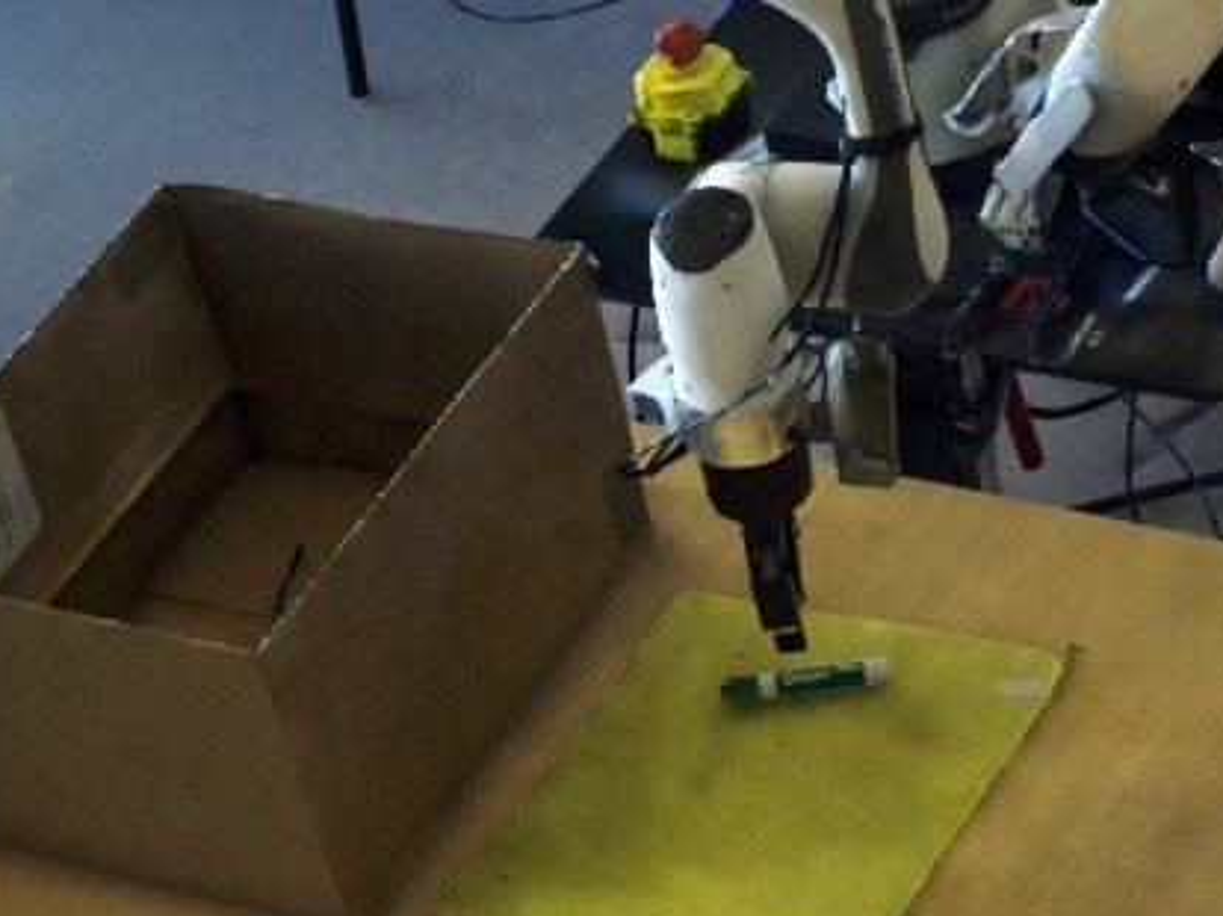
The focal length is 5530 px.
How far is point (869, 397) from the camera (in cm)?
373.8
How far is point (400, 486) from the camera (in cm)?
372.1
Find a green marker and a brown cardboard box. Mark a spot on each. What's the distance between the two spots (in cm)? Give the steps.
Green marker: pixel (819, 678), depth ≈ 386.3 cm
Brown cardboard box: pixel (323, 370), depth ≈ 409.2 cm
Offset across the image ≈ 42.8 cm
Depth offset = 409.2 - 386.3 = 22.9 cm
Straight-line distance = √(offset across the image² + depth offset²) = √(42.8² + 22.9²) = 48.5 cm
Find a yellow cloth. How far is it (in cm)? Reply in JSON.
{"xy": [787, 834], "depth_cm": 376.4}
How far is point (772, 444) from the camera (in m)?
3.695
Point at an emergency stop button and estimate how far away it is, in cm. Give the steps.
Location: (701, 84)
Edges: (651, 153), (728, 47)
Span in the image = √((728 - 651)² + (153 - 47)²) = 131 px
Real span ≈ 10.2 cm
Distance from the camera = focal length · real span / span in the image = 5530 · 10.2 / 131 = 430.6 cm
